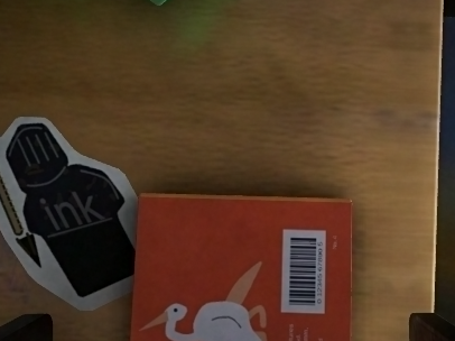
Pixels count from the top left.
Does the spot at <45, 6> lie closer than 70 mm to the tips of the claw? Reply YES or NO.
NO
Is it the spot at <222, 277> or the spot at <339, 193> that's closer to the gripper fingers?
spot at <222, 277>
